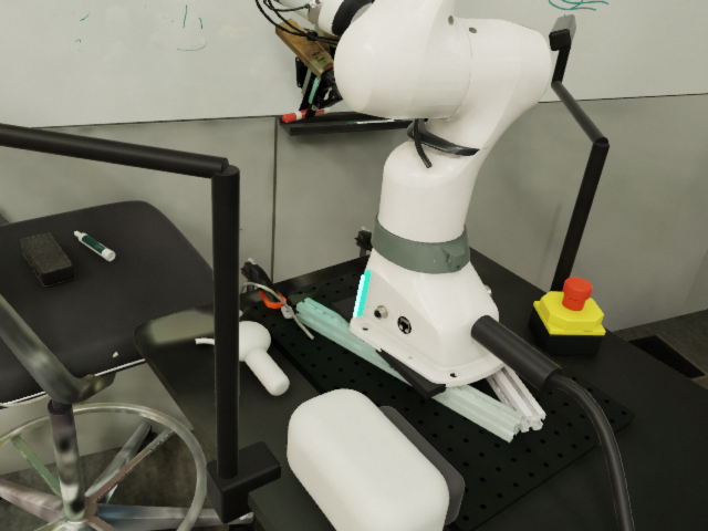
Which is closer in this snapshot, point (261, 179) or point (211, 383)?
point (211, 383)

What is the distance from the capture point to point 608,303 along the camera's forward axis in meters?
2.35

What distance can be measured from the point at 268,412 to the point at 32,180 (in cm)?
84.7

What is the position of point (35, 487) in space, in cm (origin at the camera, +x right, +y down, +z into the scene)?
(-79.8, 55.6, 162.1)

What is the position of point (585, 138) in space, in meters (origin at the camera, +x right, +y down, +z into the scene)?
(0.674, -0.368, 1.878)

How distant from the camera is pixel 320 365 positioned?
32.49 inches

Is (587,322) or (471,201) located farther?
(471,201)

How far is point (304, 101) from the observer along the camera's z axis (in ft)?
4.27

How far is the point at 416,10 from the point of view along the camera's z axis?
2.115ft

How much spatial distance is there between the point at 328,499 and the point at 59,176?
1.01 metres

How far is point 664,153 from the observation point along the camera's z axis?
2.05 meters

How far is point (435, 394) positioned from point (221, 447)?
0.862ft

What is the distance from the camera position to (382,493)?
1.862 ft

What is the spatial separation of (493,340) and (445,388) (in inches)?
3.52

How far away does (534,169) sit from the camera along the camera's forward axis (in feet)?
6.10

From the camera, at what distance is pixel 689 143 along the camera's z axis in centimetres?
207.7

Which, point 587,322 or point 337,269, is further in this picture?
point 337,269
